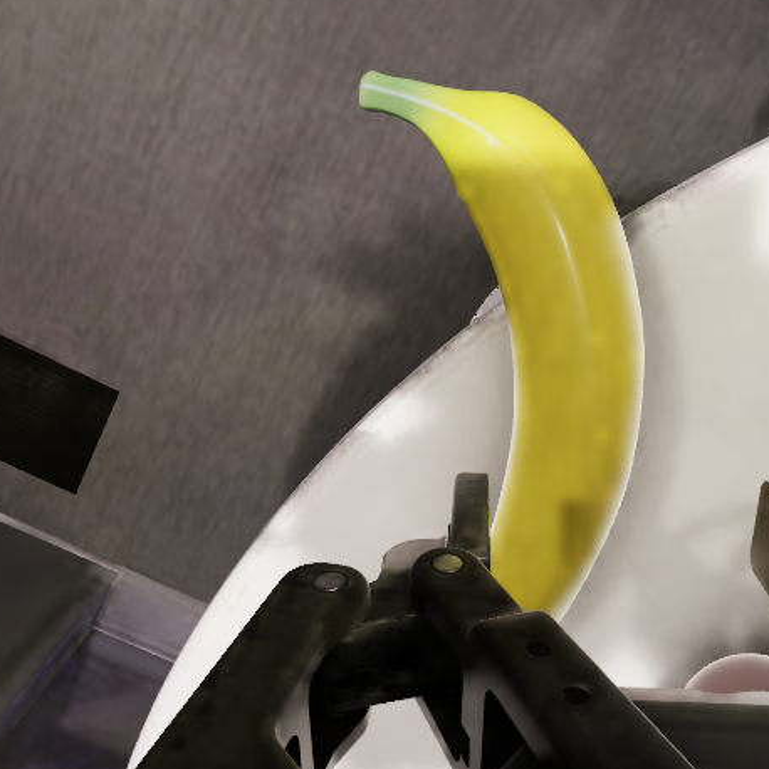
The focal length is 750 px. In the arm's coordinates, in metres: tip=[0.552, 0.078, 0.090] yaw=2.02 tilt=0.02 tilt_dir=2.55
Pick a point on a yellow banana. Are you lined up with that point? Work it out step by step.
Yellow banana: pixel (581, 417)
Where the gripper would land: (592, 461)
Error right in the picture ≈ -0.004 m
Error up in the picture ≈ 0.013 m
Picture right, in the arm's axes = (cos(yaw), sin(yaw)) = (cos(2.02), sin(2.02)) = (-0.434, 0.901)
Picture up, in the arm's axes = (-sin(yaw), cos(yaw)) = (-0.901, -0.434)
Move = error right × picture right + error up × picture up = -0.004 × (-0.434, 0.901) + 0.013 × (-0.901, -0.434) = (-0.010, -0.009) m
Target = tip + move = (0.552, 0.078) + (-0.010, -0.009) = (0.542, 0.069) m
Length of the move = √((-0.010)² + (-0.009)²) = 0.013 m
Lined up (within 0.02 m)? 0.013 < 0.02, so yes
